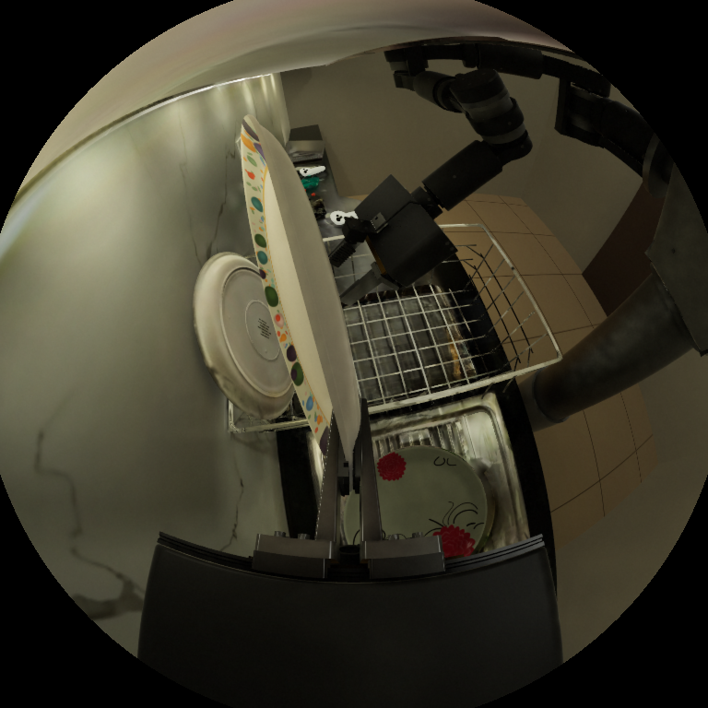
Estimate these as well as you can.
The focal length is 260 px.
how much behind point x=448, y=98 is point x=471, y=442
I need it in m.
0.320
Between the wire dish rack located at x=424, y=398 and point x=448, y=98, how far is it in m?
0.415
Distance of point x=254, y=226 from camera < 0.1 m? Reply YES or NO.
NO.
For the wire dish rack located at x=424, y=398 and point x=326, y=530, whose distance to the camera is larger?
wire dish rack located at x=424, y=398
What's the camera depth reading for point x=436, y=246 in m?
0.231
Range to point x=398, y=403 in m?
0.331
